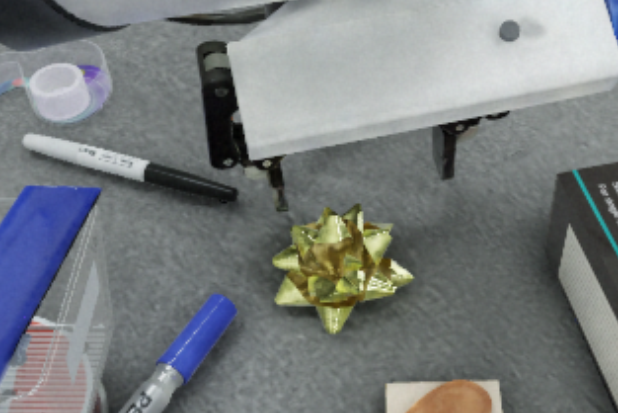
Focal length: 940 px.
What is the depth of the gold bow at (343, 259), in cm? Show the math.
Actual span ≈ 7.3 cm
Endpoints: (279, 304), (392, 225)
Span in the image = √((392 - 279)² + (304 - 225)²) = 138 px
Distance = focal length × actual span / span in the image = 940 × 7.3 / 138 = 49.7 cm
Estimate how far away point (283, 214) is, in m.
0.52
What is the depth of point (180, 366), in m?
0.44
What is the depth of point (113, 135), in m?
0.57
